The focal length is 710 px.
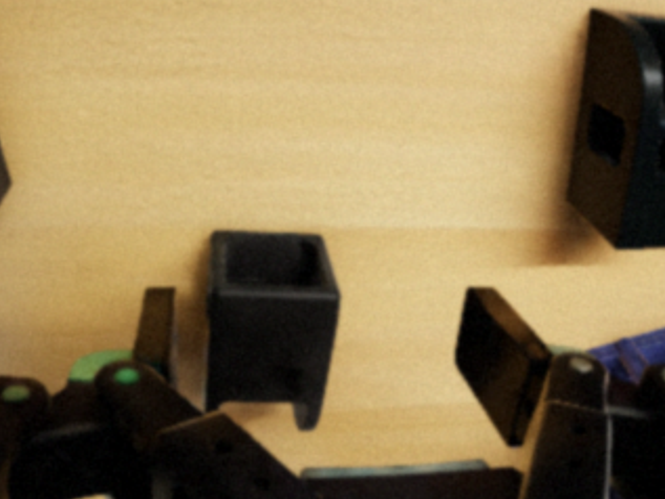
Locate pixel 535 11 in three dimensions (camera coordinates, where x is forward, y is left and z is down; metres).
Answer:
(0.249, -0.078, -0.088)

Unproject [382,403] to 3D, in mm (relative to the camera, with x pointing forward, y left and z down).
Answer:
(332, -25, 73)

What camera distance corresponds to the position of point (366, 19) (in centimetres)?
24.1

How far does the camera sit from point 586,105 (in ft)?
0.868

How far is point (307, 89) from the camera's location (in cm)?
25.1

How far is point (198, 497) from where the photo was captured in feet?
0.284

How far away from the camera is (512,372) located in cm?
14.4

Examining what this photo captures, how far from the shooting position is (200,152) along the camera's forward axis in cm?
25.6

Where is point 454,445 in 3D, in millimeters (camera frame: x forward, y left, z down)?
(356, -65, 100)

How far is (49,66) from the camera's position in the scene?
229 millimetres

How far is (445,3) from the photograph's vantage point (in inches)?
9.55

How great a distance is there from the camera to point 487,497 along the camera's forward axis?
95 mm
